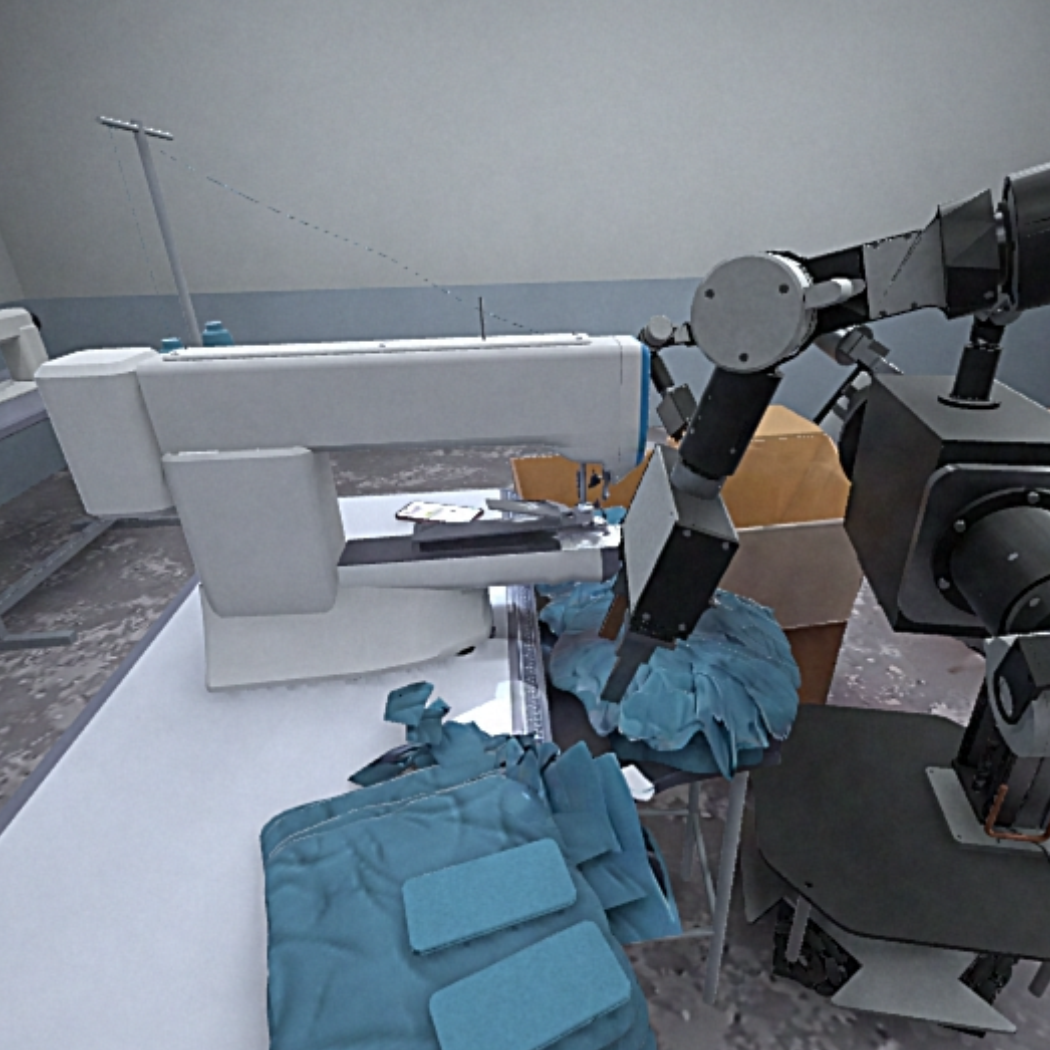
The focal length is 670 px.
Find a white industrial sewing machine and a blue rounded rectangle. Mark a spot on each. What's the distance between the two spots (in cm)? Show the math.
White industrial sewing machine: pixel (255, 525), depth ≈ 76.7 cm
Blue rounded rectangle: pixel (494, 1016), depth ≈ 40.3 cm
Difference in the image plane ≈ 45.2 cm
Depth difference = 76.7 − 40.3 = 36.4 cm
Distance = √(difference in the image plane² + depth difference²) = √(45.2² + 36.4²) = 58.0 cm
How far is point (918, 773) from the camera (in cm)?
124.4
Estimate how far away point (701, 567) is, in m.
0.43
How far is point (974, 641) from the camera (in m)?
0.94
